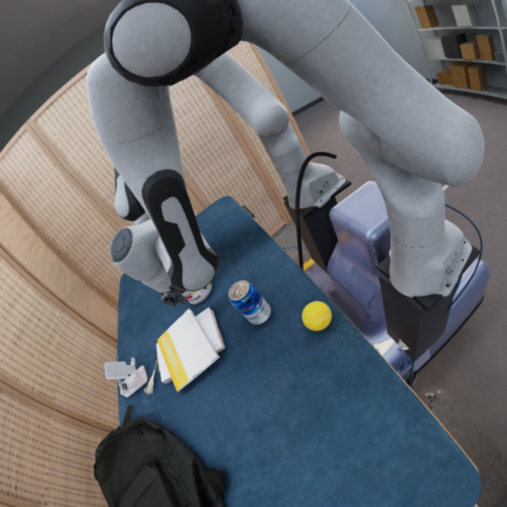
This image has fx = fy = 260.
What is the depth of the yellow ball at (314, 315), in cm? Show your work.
Physical size ≈ 6.1 cm
Edge pixels: (302, 315), (331, 315)
Size in the image = 331 - 302 = 29 px
Distance = focal length * physical size / size in the image = 260 * 6.1 / 29 = 54.7 cm
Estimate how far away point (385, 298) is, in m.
0.608
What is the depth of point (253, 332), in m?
0.628
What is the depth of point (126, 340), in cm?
85.4
